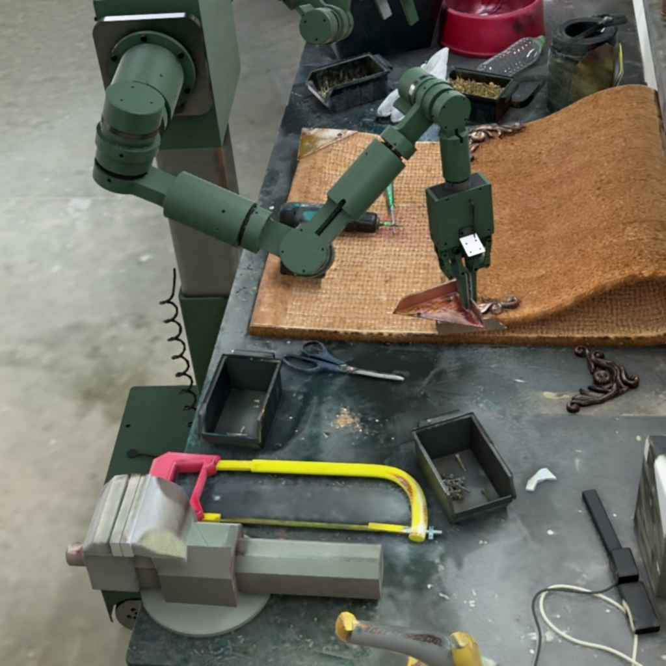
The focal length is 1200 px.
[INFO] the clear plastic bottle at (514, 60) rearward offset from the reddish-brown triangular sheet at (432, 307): 0.77 metres
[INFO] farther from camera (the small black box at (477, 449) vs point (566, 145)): point (566, 145)
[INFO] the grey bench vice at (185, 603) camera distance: 1.67 metres
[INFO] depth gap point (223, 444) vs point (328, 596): 0.27 metres
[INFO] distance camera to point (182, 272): 2.42 metres
